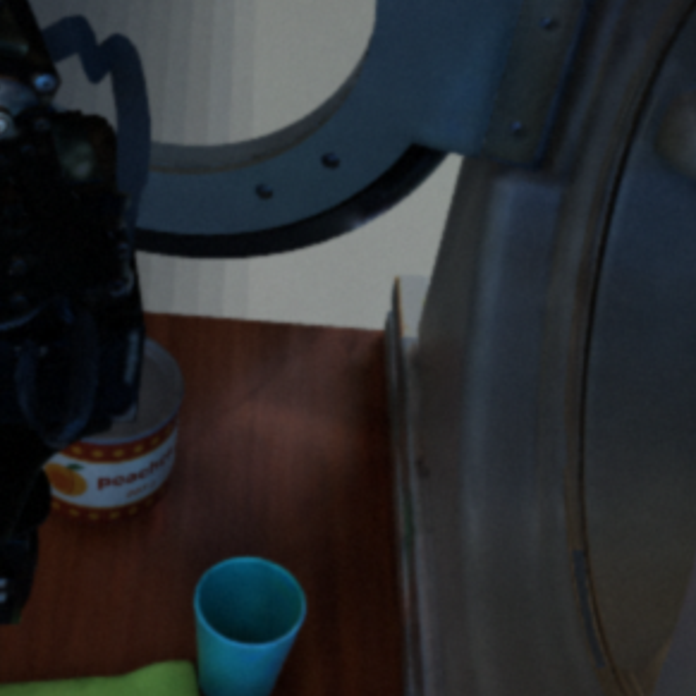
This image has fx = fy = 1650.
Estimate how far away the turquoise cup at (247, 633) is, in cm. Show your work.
Actual span ≈ 3.8 cm
Edge pixels: (196, 633), (298, 633)
Span in pixels = 298 - 196 = 102 px
Depth = focal length · actual span / span in pixels = 1650 · 3.8 / 102 = 61.5 cm
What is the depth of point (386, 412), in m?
0.762
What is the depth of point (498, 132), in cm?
59.4
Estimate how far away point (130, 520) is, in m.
0.697
